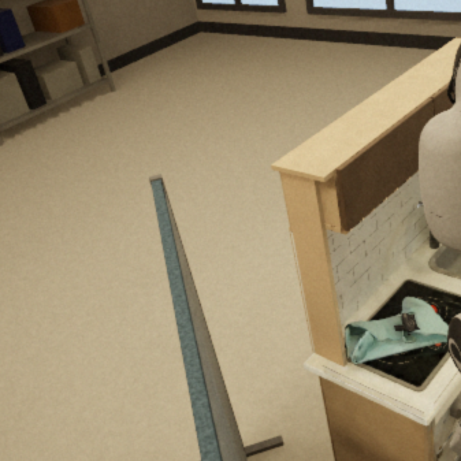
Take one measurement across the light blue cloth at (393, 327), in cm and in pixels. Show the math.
Actual size ≈ 19.3 cm
Edge pixels: (346, 339), (440, 316)
Size in the image = sqrt((440 - 346)^2 + (339 - 316)^2) = 97 px
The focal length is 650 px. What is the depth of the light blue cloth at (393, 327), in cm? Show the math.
Distance from the camera = focal length * actual size / size in the image = 650 * 19.3 / 97 = 129.3 cm
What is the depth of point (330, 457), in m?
1.909
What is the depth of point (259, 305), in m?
2.559
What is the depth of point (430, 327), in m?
1.260
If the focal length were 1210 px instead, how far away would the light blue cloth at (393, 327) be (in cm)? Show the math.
Distance from the camera = focal length * actual size / size in the image = 1210 * 19.3 / 97 = 240.8 cm
